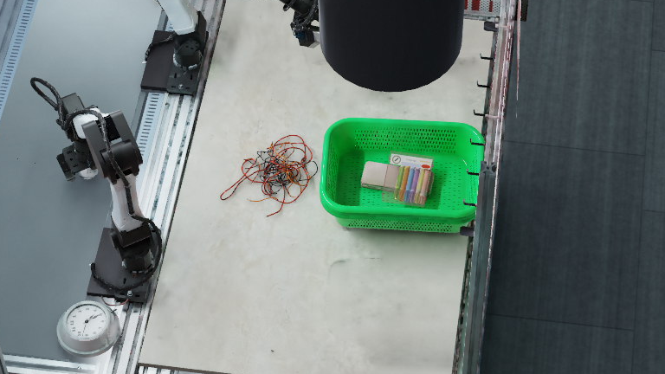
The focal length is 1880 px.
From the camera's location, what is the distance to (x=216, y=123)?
4.582 metres

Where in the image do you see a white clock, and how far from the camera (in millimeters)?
(74, 332), 4178 millimeters

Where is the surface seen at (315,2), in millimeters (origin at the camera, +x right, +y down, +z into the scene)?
(-39, -429, 4354)

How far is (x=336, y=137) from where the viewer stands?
4428 millimetres

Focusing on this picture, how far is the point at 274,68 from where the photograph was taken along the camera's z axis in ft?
15.353

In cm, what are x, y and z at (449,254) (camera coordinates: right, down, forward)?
(27.2, 15.8, 434.6)

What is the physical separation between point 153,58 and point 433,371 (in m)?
1.116

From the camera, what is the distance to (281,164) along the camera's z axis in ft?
14.654

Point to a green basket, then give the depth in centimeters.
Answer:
(457,224), 432.5 centimeters

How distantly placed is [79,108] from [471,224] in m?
0.954

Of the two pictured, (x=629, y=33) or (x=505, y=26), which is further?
(x=629, y=33)

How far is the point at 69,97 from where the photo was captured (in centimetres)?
430.6

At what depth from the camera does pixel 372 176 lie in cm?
441.8

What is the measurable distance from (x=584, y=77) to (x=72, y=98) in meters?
1.894

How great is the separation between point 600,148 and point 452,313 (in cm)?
137.8

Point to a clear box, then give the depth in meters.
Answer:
[409,166], 4.410 meters

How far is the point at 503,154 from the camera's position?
5.460m

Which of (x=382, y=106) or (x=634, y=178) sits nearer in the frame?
(x=382, y=106)

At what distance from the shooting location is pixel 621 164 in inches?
213.85

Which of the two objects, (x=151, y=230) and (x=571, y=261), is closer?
(x=151, y=230)
